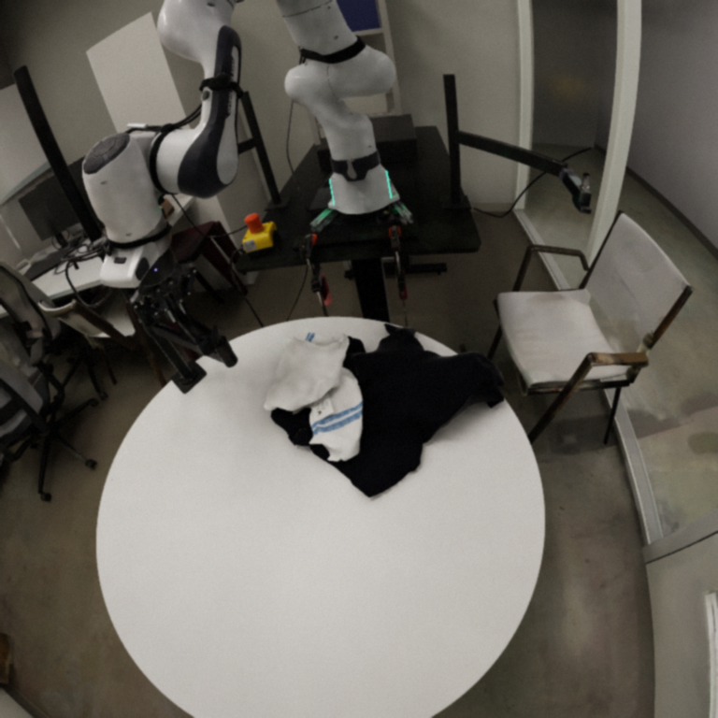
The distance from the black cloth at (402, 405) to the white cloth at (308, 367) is 19.5 cm.
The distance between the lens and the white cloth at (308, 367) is 68.3 cm.
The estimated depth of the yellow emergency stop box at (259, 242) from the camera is 83.0 cm.
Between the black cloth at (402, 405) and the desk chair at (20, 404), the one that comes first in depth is the black cloth.
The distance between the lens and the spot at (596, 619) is 81.4 cm.
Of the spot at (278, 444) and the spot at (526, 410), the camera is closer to the spot at (278, 444).
